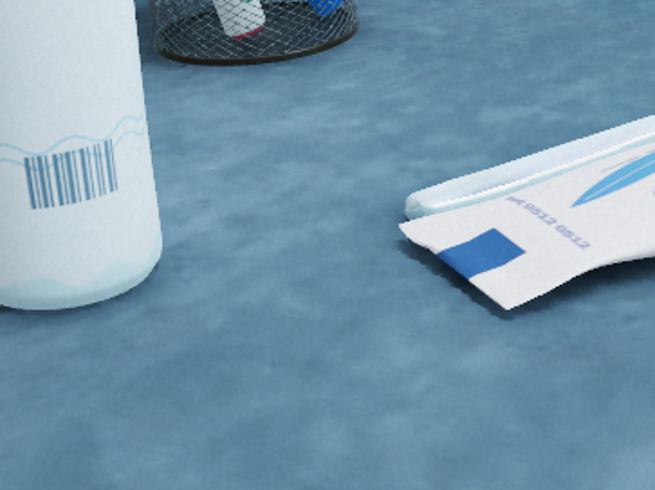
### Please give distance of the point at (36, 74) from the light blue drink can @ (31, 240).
4.4 cm.

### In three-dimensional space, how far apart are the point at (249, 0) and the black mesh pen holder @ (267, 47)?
2.4 cm.

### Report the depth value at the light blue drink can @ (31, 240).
38.3 cm.

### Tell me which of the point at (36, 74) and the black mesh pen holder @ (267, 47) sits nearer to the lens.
The point at (36, 74).

